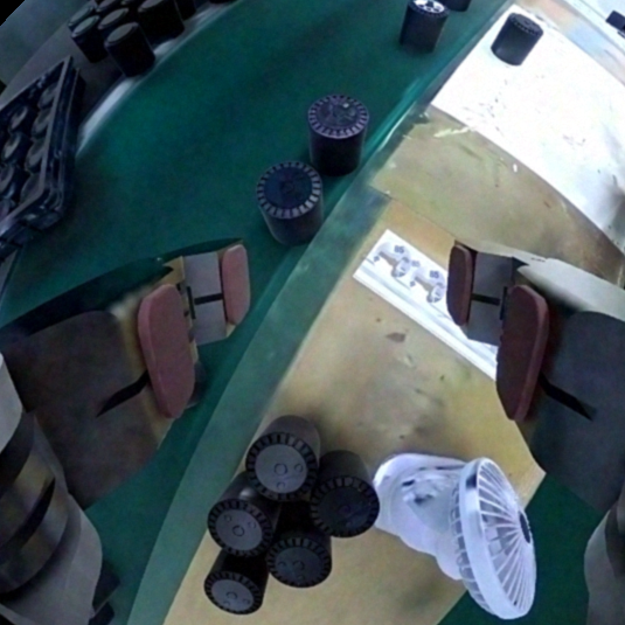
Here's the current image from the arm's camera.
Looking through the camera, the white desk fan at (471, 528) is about 16.6 centimetres away.
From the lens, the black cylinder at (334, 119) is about 29.8 centimetres away.
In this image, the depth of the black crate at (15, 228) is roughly 34.1 centimetres.
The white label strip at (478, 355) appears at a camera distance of 33.1 centimetres.
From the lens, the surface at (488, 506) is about 20.1 centimetres away.
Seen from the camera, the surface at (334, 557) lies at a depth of 31.3 centimetres.
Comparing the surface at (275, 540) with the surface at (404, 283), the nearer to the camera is the surface at (275, 540).
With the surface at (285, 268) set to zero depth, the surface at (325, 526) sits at -12.4 centimetres.
